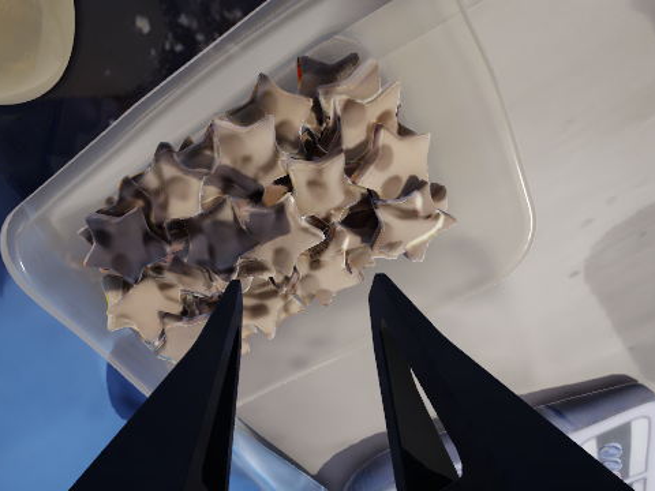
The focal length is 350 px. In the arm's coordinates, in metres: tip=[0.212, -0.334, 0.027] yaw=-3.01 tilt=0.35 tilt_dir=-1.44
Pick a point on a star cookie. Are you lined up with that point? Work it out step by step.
Star cookie: pixel (264, 225)
Spot straight below the gripper: (300, 248)
Error right in the image: about -0.016 m
Error up in the image: about 0.010 m
Image right, in the arm's axes = (cos(yaw), sin(yaw)) = (cos(-3.01), sin(-3.01)) = (-0.991, -0.131)
Image up, in the arm's axes = (-sin(yaw), cos(yaw)) = (0.131, -0.991)
Move = error right * image right + error up * image up = -0.016 * (-0.991, -0.131) + 0.010 * (0.131, -0.991) = (0.017, -0.008) m
New position = tip + move = (0.212, -0.334) + (0.017, -0.008) = (0.229, -0.342) m
Length of the move = sqrt(0.017^2 + (-0.008)^2) = 0.019 m
Lined up (within 0.02 m)? 0.019 < 0.02, so yes
